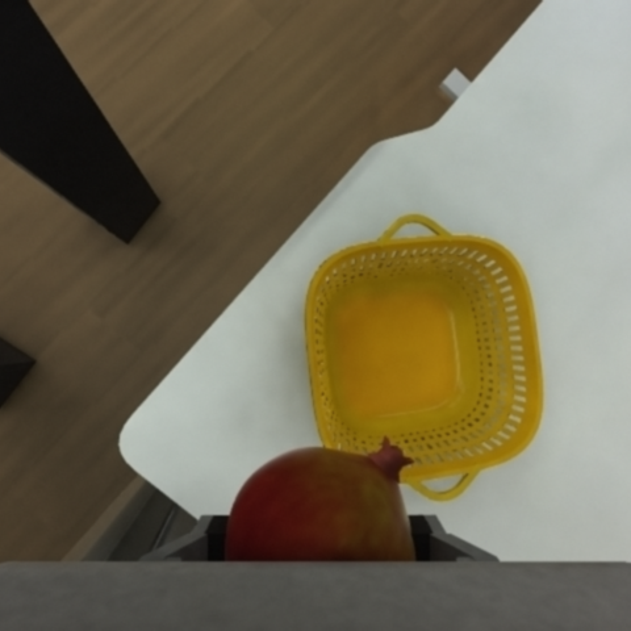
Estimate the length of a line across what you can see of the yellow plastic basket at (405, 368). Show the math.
True span ~ 20.0 cm
Opposite edges: (309, 372), (538, 343)
Span in pixels = sqrt((538 - 309)**2 + (372 - 343)**2) = 231 px
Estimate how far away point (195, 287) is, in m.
1.12
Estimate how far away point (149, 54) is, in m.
1.13
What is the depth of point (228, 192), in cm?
114.9
